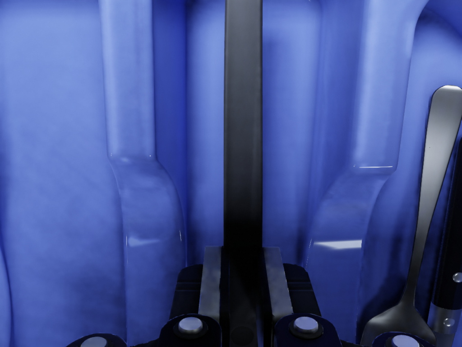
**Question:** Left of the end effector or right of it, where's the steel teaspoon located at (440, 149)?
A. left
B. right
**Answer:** B.

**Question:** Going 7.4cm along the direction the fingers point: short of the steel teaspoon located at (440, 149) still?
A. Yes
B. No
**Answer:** B.

